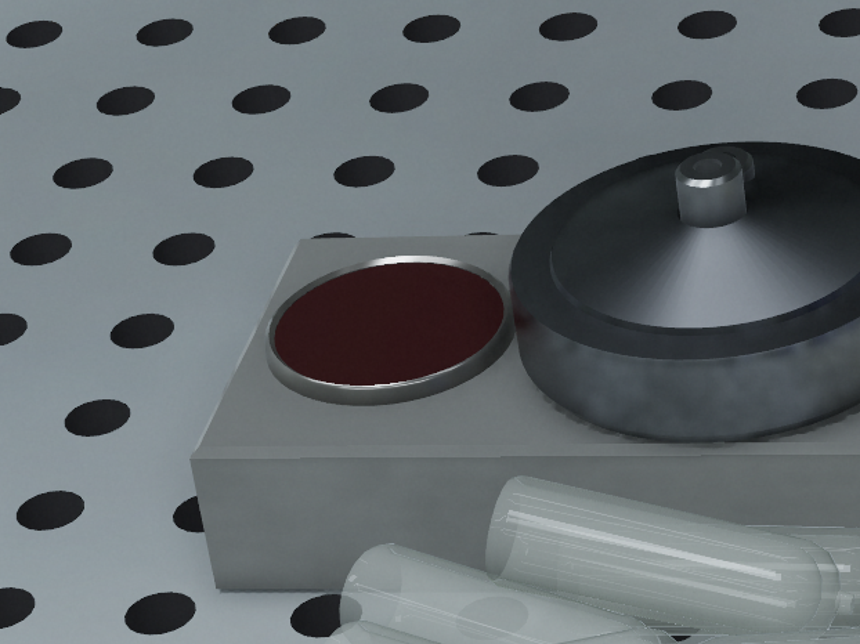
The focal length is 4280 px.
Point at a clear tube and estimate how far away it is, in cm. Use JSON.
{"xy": [719, 554], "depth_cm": 56.0}
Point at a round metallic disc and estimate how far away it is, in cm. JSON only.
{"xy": [739, 336], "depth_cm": 57.4}
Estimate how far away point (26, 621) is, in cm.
60.7
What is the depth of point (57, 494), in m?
0.635
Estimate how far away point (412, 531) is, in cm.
59.5
